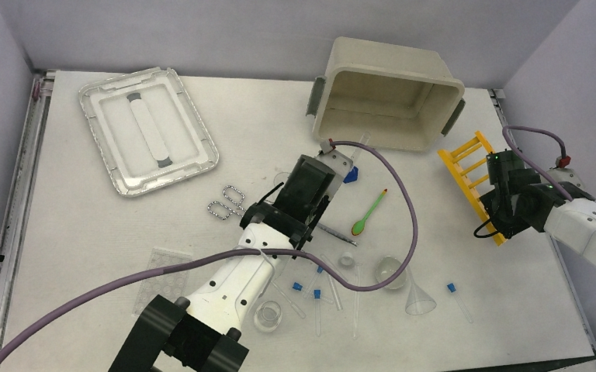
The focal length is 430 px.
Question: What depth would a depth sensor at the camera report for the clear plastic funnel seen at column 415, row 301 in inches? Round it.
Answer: 32 in

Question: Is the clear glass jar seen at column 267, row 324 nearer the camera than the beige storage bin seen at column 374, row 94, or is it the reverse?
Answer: the clear glass jar

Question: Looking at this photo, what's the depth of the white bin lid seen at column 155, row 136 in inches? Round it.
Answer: 37 in

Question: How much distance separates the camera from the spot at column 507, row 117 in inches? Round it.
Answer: 48 in

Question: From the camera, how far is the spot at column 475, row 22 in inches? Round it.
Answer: 39 in

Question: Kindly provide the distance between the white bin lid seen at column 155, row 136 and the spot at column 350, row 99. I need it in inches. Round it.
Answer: 19 in

